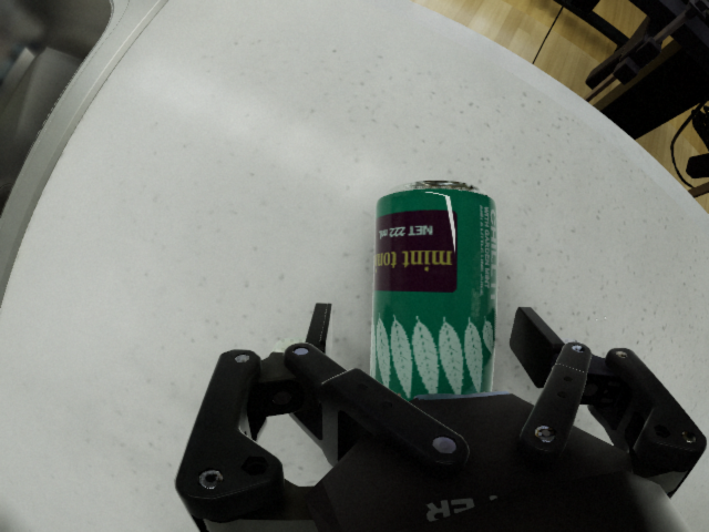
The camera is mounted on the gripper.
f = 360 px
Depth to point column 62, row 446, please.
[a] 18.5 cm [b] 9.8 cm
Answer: a
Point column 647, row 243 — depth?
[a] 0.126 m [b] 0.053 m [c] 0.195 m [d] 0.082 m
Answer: c
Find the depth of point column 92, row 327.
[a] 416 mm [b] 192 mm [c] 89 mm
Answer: b
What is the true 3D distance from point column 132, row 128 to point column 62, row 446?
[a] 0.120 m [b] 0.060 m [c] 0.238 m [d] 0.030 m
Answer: c
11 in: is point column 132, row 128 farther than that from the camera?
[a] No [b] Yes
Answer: a
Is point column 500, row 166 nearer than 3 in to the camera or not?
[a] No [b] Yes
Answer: a
